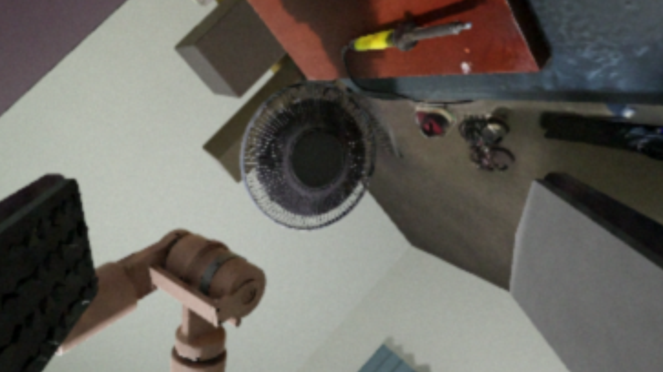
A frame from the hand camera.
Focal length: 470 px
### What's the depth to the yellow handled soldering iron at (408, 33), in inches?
17 inches

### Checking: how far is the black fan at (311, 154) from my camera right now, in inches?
45 inches

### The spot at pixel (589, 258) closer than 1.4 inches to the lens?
no

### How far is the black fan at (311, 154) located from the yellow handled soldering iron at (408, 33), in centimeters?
73 centimeters

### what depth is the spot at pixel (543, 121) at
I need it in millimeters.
1686 millimeters

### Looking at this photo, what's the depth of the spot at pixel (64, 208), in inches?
3 inches

